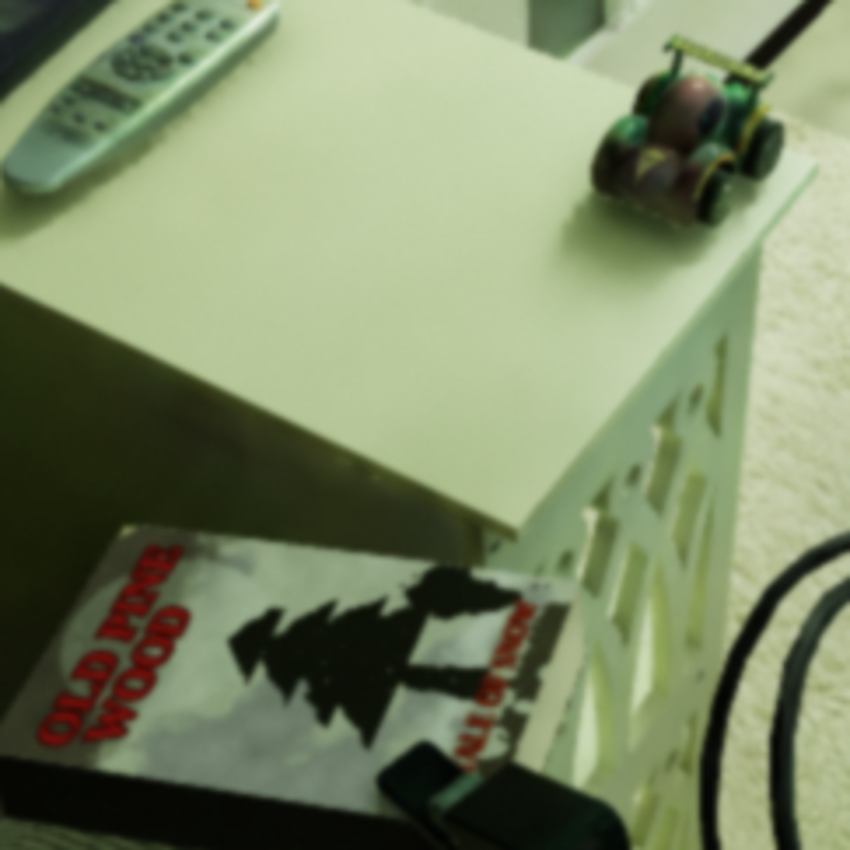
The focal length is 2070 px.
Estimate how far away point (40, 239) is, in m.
0.888
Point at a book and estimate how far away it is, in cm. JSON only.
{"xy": [260, 690], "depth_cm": 67.2}
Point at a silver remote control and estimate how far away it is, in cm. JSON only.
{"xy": [134, 103], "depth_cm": 92.0}
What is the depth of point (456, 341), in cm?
85.3
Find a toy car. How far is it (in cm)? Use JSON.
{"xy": [687, 148], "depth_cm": 89.2}
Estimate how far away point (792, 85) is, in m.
2.199
